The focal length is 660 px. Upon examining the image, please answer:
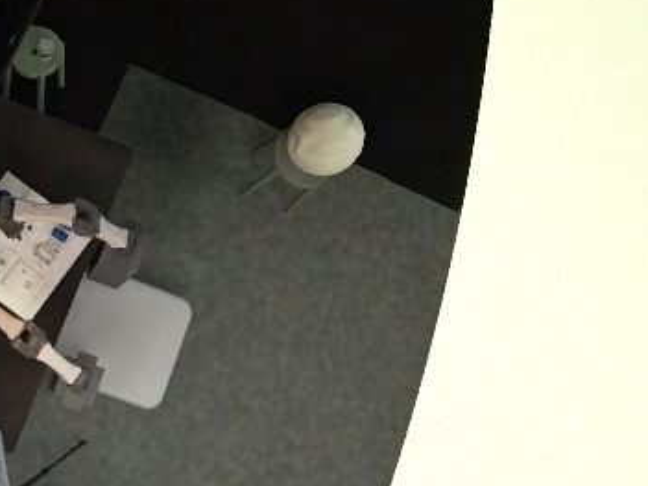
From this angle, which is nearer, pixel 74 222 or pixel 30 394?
pixel 74 222

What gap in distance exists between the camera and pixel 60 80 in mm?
2873

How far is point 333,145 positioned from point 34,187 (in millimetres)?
1170

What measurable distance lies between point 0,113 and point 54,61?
495 mm

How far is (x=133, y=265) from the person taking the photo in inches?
88.57

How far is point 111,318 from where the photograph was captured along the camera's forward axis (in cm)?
267.5

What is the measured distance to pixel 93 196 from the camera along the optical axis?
7.303ft

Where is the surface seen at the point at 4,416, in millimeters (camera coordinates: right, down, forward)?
(-1038, 601, 1955)

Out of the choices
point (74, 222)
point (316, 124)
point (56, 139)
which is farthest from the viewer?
point (316, 124)

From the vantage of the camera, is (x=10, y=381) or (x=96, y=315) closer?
(x=10, y=381)

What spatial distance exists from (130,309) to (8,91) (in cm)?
118.2

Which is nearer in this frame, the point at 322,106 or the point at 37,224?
the point at 37,224

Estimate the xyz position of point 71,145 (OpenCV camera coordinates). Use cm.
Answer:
(-90.6, -35.1, 222.2)

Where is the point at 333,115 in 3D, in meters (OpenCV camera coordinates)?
(0.043, -0.505, 2.599)

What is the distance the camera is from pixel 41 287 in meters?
2.08

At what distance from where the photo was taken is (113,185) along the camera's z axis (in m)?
2.27

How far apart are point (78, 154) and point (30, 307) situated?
0.58m

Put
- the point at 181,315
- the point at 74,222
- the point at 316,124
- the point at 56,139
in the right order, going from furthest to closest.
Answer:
the point at 181,315 → the point at 316,124 → the point at 56,139 → the point at 74,222

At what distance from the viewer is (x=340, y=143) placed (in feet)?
8.56

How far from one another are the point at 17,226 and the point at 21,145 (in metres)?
0.39

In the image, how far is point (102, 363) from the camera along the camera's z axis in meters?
2.62

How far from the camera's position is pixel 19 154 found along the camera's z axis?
2.13 metres

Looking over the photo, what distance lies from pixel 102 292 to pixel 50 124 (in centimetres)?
80.4
